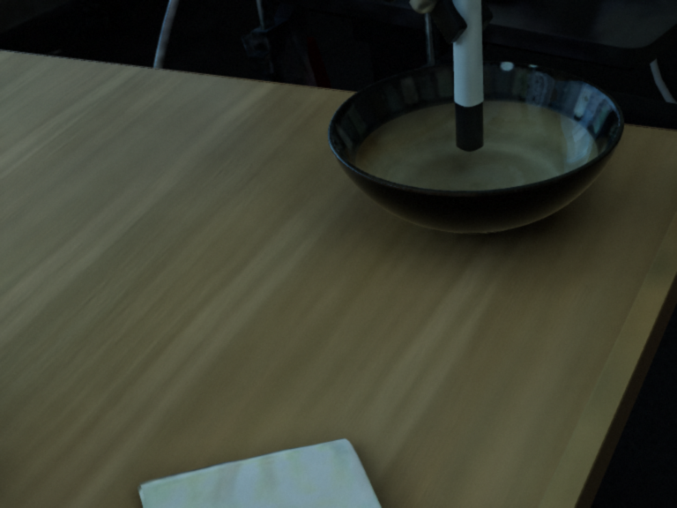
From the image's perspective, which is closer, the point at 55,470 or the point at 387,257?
the point at 55,470

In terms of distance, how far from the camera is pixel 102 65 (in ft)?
4.148

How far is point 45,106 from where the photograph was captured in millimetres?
1199

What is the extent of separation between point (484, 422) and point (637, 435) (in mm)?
1180

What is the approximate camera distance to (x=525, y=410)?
797 mm

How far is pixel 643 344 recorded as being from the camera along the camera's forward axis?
843 mm

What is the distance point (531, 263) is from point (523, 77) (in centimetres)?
17.9

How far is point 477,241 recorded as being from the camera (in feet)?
3.143

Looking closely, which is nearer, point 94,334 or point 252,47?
point 94,334

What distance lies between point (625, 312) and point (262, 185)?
0.305 m

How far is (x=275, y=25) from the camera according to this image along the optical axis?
1443 mm

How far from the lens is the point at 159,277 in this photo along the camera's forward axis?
3.114ft

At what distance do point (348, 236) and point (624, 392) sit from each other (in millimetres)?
248

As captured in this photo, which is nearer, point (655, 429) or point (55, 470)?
point (55, 470)

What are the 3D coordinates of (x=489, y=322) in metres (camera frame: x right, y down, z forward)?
(0.093, 0.042, 0.875)

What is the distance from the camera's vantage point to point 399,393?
0.820 meters

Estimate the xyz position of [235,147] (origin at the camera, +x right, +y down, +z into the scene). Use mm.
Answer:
(-80, -83, 1106)
